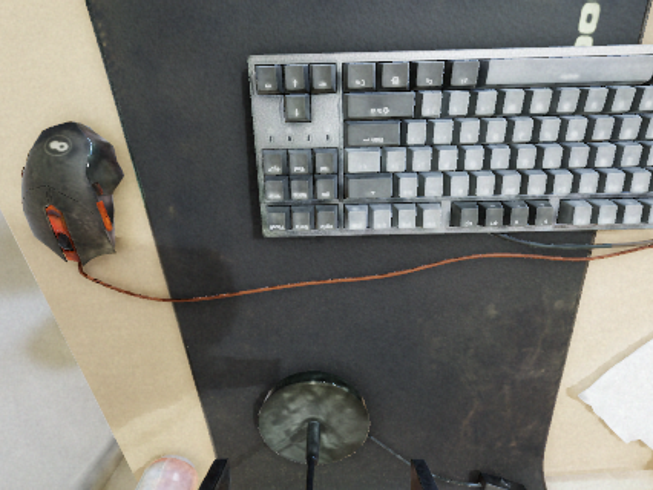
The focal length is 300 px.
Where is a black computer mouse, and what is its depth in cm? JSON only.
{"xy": [51, 192], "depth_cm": 23.2}
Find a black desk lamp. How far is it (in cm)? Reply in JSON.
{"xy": [328, 429], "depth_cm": 33.2}
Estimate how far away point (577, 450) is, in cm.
37.4
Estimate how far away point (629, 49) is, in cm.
21.2
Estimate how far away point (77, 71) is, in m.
0.237
